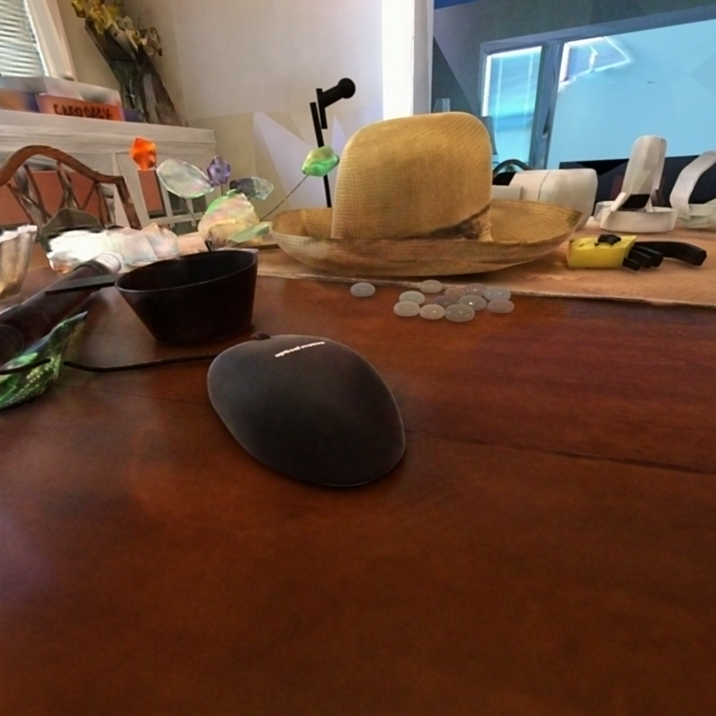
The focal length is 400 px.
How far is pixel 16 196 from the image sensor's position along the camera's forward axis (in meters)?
1.005

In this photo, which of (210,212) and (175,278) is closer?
(175,278)

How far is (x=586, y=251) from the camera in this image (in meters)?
0.388

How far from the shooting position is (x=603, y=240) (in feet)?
1.306

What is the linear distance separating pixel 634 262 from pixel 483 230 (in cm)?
14.1

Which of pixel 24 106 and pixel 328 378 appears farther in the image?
pixel 24 106

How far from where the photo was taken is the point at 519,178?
0.571m

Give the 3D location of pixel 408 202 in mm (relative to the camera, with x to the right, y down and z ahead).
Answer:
(49, -150, 390)

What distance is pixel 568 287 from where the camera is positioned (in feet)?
1.117

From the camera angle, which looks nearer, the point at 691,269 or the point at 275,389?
the point at 275,389

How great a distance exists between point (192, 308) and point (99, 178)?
47.57 inches

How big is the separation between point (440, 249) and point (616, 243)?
0.194 metres

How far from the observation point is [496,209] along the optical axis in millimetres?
557

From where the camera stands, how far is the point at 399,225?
1.311 ft

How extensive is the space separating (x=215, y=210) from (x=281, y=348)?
46.4 centimetres

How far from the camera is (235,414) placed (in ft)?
0.495

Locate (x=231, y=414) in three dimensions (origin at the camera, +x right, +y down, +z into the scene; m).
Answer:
(-0.048, 0.022, 0.154)

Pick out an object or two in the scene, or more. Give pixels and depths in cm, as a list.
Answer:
- black computer mouse (344, 410): 13.6 cm
- black container (210, 295): 23.8 cm
- artificial flowers (231, 211): 55.8 cm
- side chair (125, 195): 120.4 cm
- straw hat (396, 168): 38.3 cm
